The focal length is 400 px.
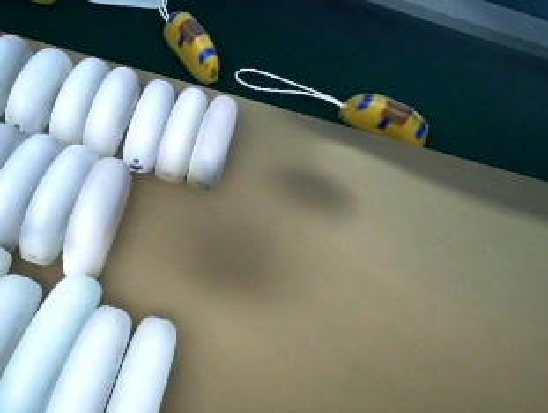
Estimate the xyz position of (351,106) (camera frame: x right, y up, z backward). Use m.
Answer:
(0.082, 0.109, -0.441)

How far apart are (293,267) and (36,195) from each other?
197 mm

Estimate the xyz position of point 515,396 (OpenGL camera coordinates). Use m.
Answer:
(0.173, -0.136, -0.333)

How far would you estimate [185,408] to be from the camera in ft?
0.850

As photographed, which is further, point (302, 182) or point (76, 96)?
point (302, 182)

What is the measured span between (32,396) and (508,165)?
0.511m

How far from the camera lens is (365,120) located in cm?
44.3

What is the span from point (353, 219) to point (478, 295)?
117 millimetres

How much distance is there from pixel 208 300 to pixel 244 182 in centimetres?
10.8

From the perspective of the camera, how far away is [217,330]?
0.942 feet

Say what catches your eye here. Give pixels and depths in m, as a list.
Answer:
- yellow toy [199, 60]: 0.407 m

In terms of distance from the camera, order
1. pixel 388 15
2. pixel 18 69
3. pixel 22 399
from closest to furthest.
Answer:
pixel 22 399, pixel 18 69, pixel 388 15

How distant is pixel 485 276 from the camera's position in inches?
14.96

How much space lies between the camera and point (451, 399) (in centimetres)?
31.6

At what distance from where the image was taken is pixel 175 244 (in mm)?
307

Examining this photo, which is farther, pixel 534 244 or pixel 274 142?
pixel 534 244

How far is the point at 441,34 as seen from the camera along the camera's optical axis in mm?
607

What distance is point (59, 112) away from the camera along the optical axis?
0.296 meters
